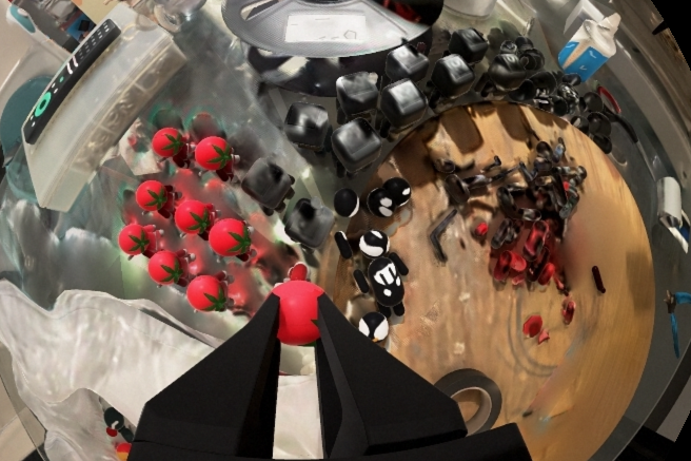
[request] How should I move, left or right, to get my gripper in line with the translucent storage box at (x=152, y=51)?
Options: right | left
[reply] left
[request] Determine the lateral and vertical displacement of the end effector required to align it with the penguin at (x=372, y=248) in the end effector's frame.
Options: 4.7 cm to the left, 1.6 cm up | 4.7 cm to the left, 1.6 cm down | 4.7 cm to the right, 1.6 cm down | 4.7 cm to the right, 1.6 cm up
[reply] 4.7 cm to the right, 1.6 cm down
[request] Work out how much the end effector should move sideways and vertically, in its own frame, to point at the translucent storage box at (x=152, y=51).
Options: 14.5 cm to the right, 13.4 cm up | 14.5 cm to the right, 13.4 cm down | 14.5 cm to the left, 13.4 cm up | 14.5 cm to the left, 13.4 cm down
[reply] 14.5 cm to the left, 13.4 cm up
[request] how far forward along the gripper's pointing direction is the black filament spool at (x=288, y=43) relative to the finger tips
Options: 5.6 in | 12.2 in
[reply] 5.6 in
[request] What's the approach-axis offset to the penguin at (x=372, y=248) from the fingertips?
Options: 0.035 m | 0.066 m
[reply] 0.066 m
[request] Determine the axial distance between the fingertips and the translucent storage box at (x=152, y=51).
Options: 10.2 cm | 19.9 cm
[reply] 19.9 cm
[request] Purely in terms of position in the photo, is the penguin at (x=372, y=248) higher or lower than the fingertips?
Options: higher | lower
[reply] higher
